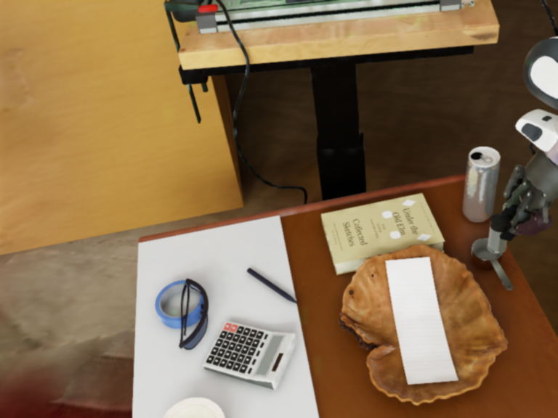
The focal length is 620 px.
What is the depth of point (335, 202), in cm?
128.7
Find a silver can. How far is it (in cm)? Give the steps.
Pixel: (475, 183)
Opposite edges: (465, 182), (496, 186)
Size in pixels = √((496 - 465)² + (186 - 182)²) = 31 px
True size ≈ 5.7 cm
Distance from the camera = focal length · true size / size in pixels = 620 · 5.7 / 31 = 114.0 cm
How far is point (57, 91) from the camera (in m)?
1.594
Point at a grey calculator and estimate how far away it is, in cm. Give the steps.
Pixel: (263, 349)
Opposite edges: (241, 380), (257, 328)
Size in pixels = √((257 - 241)² + (380 - 328)²) = 54 px
True size ≈ 9.7 cm
Distance from the camera = focal length · true size / size in pixels = 620 · 9.7 / 54 = 111.4 cm
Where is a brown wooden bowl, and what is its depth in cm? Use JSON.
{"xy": [372, 329], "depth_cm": 104.9}
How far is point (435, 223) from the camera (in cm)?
117.1
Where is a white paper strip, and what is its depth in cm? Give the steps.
Pixel: (410, 321)
Opposite edges: (396, 326), (440, 316)
Size in pixels = √((440 - 396)² + (326 - 316)²) = 45 px
True size ≈ 7.8 cm
Distance from the camera = focal length · true size / size in pixels = 620 · 7.8 / 45 = 107.5 cm
